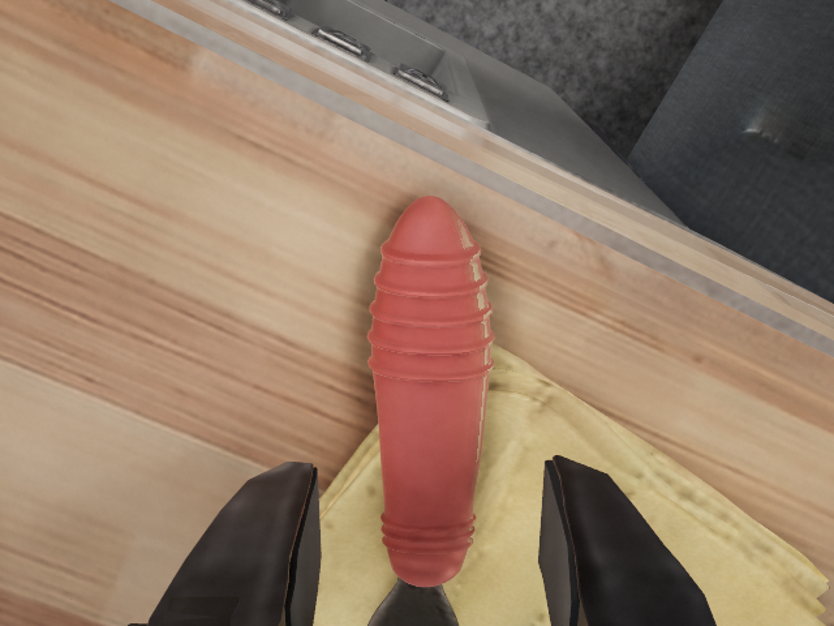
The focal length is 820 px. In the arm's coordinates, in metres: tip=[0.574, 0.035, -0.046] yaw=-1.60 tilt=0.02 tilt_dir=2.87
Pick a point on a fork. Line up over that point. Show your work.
Fork: pixel (438, 398)
Spot straight below the gripper: (429, 464)
Offset right in the image ≈ 0.002 m
Offset up in the image ≈ 0.015 m
Image right, in the arm's axes = (cos(yaw), sin(yaw)) = (cos(-1.60), sin(-1.60)) = (-0.029, -1.000)
Image up, in the arm's axes = (-sin(yaw), cos(yaw)) = (1.000, -0.029)
Move = offset right × image right + offset up × image up = 0.002 × (-0.029, -1.000) + 0.015 × (1.000, -0.029) = (0.015, -0.002) m
New position = tip + move = (0.574, 0.035) + (0.015, -0.002) = (0.589, 0.033) m
Distance to move = √(0.015² + (-0.002)²) = 0.015 m
Lined up already (within 0.02 m)? 0.015 < 0.02, so yes
